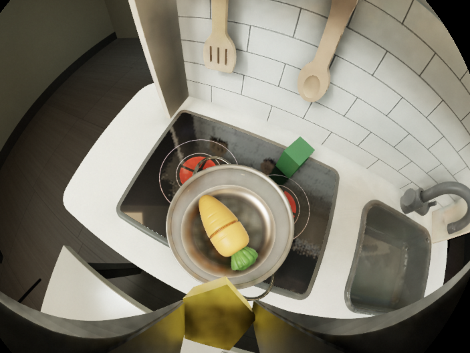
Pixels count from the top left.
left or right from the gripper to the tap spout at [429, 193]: Right.
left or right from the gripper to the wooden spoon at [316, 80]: Right.
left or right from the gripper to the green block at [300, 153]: Right.
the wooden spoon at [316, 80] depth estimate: 16.5cm.
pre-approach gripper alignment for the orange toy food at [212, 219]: Left by 0.5cm, then up by 0.4cm.
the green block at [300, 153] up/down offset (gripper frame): Up by 6.6cm.
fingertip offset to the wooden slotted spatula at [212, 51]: Left by 0.7cm, then up by 18.9cm, then forward by 15.2cm.
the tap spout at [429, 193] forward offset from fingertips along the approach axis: 8.2cm.
